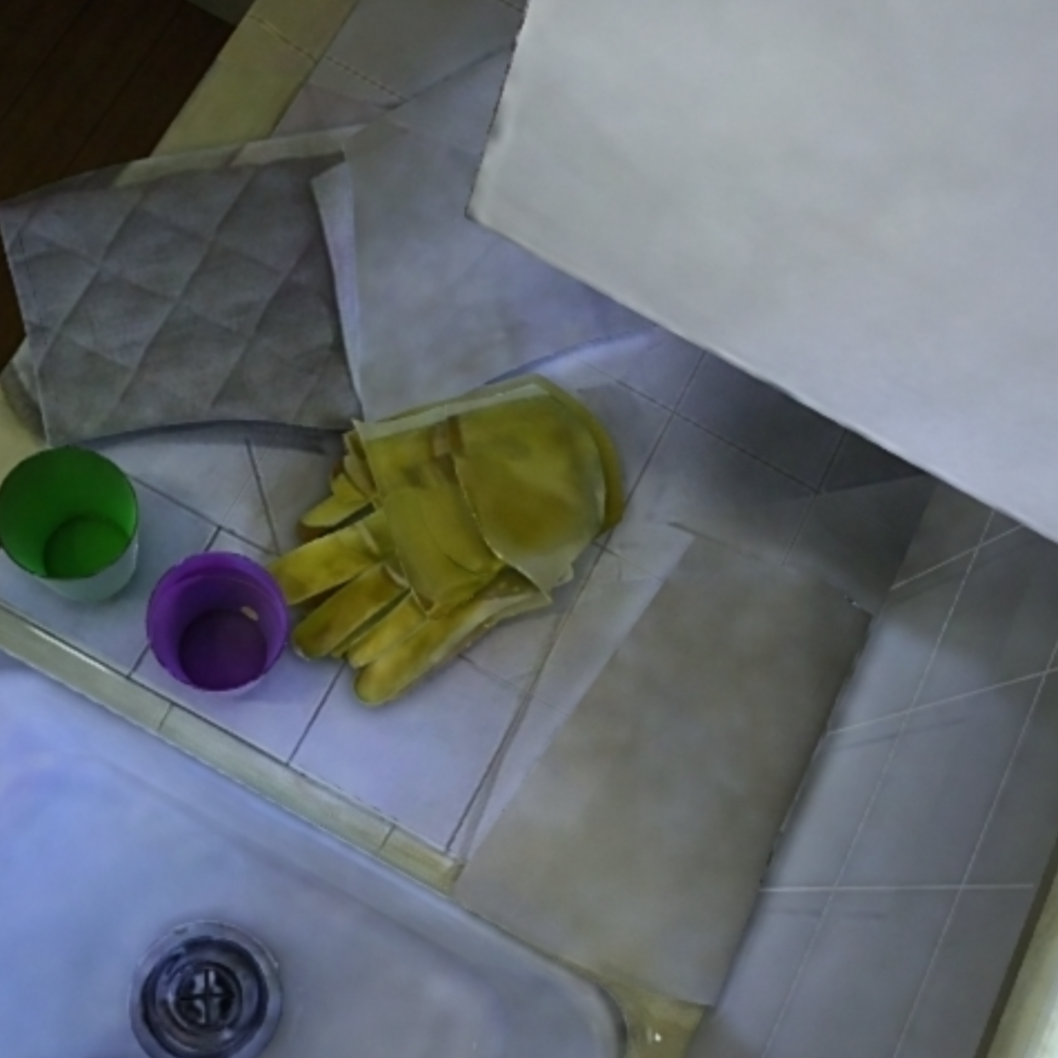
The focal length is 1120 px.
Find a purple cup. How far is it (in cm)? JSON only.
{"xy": [205, 654], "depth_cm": 67.8}
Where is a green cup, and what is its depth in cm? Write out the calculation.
Position in the image: (81, 541)
Edges: (65, 447), (65, 595)
Span in pixels = 595 - 447 = 148 px
Actual span ≈ 8.2 cm
Depth = focal length · actual span / span in pixels = 1120 · 8.2 / 148 = 62.1 cm
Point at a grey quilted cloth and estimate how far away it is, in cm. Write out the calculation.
Position in the image: (216, 321)
Edges: (18, 297), (355, 276)
Span in pixels = √((355 - 18)² + (297 - 276)²) = 338 px
Actual span ≈ 20.8 cm
Depth = focal length · actual span / span in pixels = 1120 · 20.8 / 338 = 68.9 cm
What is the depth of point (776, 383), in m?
0.36
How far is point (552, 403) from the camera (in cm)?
70.9
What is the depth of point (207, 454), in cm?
70.6
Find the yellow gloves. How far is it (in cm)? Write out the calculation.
Position in the image: (445, 467)
Edges: (300, 605), (597, 421)
Span in pixels = √((597 - 300)² + (605 - 421)²) = 349 px
Actual span ≈ 22.8 cm
Depth = focal length · actual span / span in pixels = 1120 · 22.8 / 349 = 73.2 cm
